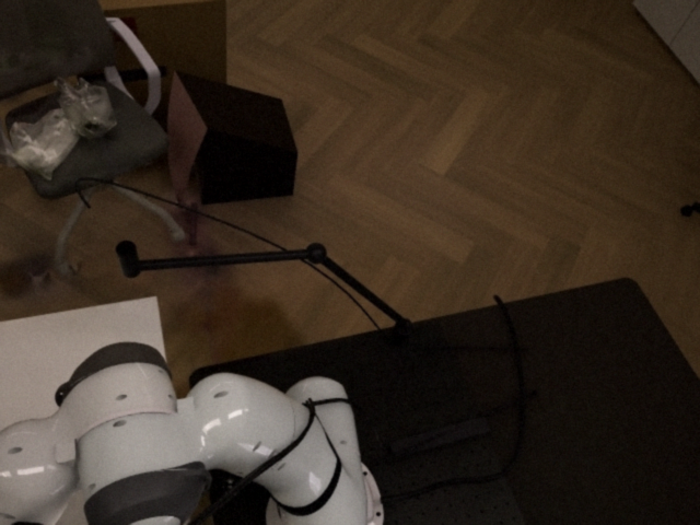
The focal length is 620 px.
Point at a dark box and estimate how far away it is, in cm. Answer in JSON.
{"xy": [254, 138], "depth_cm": 236.4}
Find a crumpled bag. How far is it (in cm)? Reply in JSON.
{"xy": [50, 140], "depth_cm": 208.8}
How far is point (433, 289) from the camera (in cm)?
254.6
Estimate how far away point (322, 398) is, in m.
0.902
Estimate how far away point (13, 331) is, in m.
1.407
